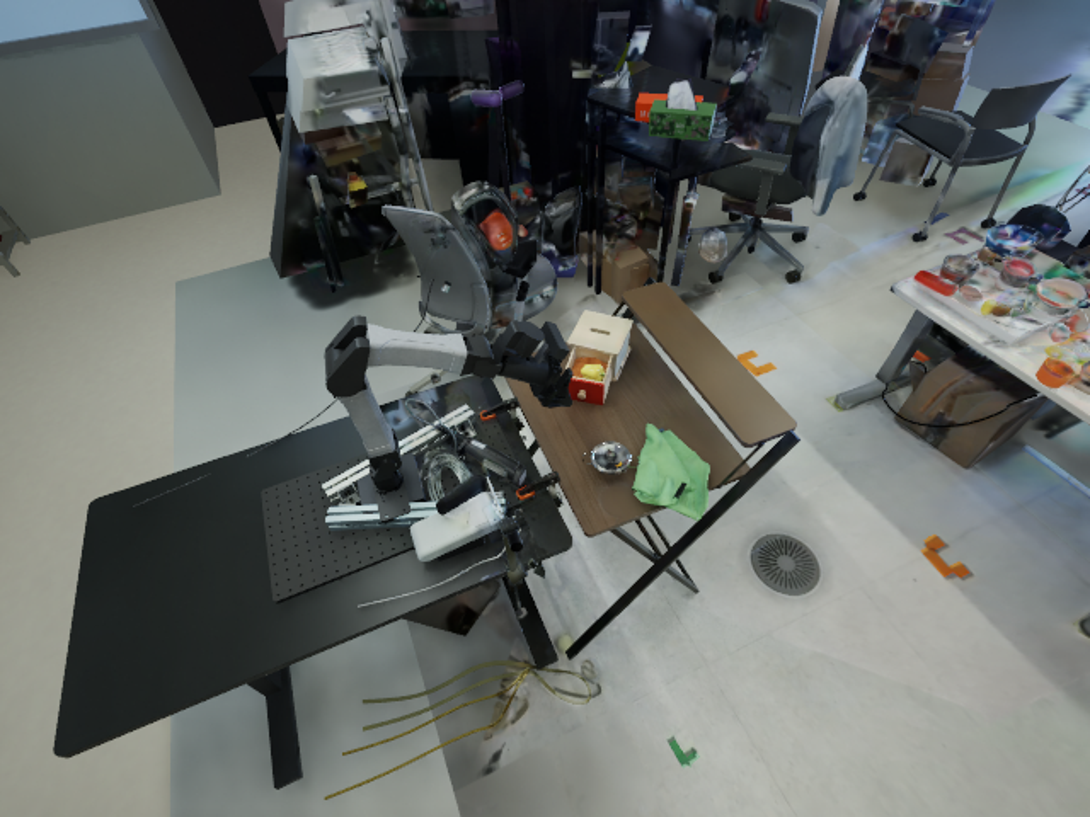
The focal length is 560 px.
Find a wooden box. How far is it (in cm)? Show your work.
Position in the image: (602, 325)
Edge pixels: (575, 327), (628, 353)
Apparent size = sqrt((628 - 575)^2 + (353 - 327)^2) = 59 px
Actual size ≈ 17.4 cm
Depth = focal length * actual size / apparent size = 560 * 17.4 / 59 = 165.2 cm
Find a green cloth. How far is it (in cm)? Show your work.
Position in the image: (682, 477)
Edge pixels: (638, 460), (706, 483)
Apparent size = sqrt((706 - 638)^2 + (483 - 460)^2) = 72 px
Actual size ≈ 17.1 cm
Depth = focal length * actual size / apparent size = 560 * 17.1 / 72 = 133.0 cm
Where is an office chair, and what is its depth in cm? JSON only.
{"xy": [813, 155], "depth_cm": 246.6}
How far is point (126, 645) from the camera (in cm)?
113.8
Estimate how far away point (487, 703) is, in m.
1.72
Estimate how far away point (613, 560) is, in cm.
200.8
